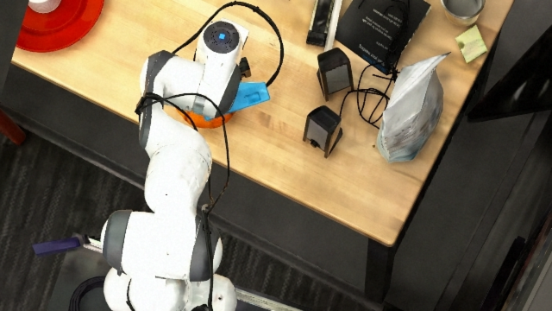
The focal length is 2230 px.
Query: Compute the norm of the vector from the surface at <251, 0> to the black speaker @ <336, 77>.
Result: Between the surface at <251, 0> and the black speaker @ <336, 77>, the distance is 0.29 meters.
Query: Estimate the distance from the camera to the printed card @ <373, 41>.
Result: The printed card @ <373, 41> has a depth from the camera of 4.63 meters.
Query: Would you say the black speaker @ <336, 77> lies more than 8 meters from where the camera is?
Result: No
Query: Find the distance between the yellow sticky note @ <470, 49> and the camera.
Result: Measured from the camera, the yellow sticky note @ <470, 49> is 4.62 meters away.
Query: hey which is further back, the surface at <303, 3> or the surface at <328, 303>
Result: Between the surface at <303, 3> and the surface at <328, 303>, the more distant from the lens is the surface at <328, 303>.
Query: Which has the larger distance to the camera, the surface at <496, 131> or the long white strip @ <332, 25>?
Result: In terms of distance to the camera, between the surface at <496, 131> and the long white strip @ <332, 25> the larger belongs to the surface at <496, 131>.
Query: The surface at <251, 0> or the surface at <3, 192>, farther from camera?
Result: Checking the surface at <251, 0> against the surface at <3, 192>, the farther from the camera turns out to be the surface at <3, 192>.
